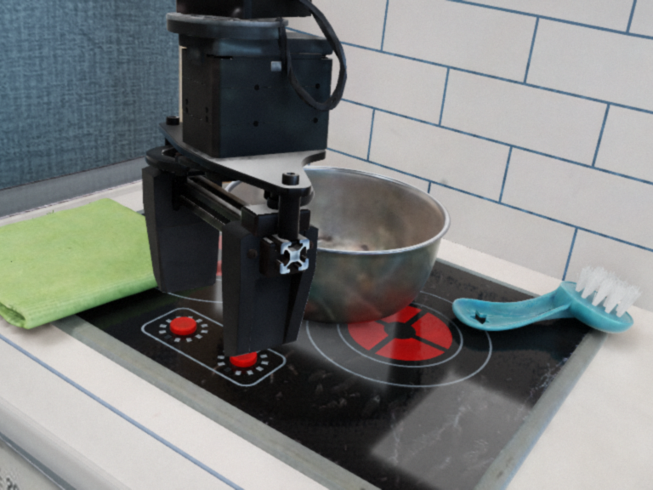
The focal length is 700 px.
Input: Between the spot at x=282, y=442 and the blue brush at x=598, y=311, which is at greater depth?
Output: blue brush at x=598, y=311
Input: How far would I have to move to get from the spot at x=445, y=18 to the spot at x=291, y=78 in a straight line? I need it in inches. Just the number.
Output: 8.6
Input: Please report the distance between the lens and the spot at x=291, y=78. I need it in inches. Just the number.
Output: 9.1
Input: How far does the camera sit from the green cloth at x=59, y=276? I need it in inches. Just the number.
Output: 13.4
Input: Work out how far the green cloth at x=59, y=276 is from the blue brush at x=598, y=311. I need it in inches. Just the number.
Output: 10.4
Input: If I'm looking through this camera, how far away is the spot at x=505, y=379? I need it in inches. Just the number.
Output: 12.3
